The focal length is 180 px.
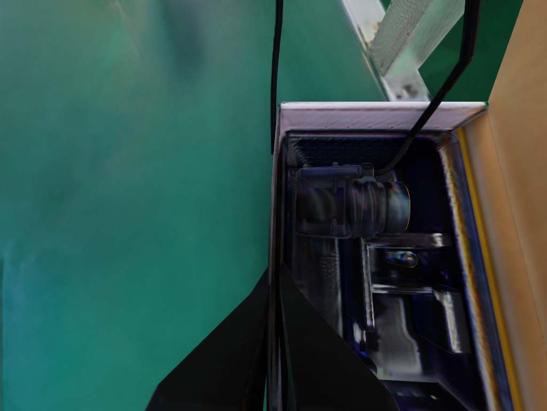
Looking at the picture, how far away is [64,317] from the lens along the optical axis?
156 mm

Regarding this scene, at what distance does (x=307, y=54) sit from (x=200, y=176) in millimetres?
180

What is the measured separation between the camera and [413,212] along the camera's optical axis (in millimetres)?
135

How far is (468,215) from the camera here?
9.9cm

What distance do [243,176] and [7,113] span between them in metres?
0.281

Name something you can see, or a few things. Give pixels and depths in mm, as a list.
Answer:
- black cord [469, 31]: 68 mm

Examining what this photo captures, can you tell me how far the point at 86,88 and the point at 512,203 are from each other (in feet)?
1.214

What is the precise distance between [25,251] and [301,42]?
13.92 inches

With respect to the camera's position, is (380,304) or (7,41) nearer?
(380,304)

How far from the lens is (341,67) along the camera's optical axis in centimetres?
19.2

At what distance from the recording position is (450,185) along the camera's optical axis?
108 mm

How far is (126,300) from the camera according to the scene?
0.515 ft

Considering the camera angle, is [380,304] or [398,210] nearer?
[398,210]

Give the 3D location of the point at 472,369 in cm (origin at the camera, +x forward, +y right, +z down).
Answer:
(9.4, 10.6, 8.7)

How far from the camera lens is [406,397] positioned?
102 mm

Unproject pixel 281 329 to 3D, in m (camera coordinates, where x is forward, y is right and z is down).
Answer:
(0.084, 0.004, 0.059)

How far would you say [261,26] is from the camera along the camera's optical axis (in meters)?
0.206

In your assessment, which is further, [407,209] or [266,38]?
[266,38]
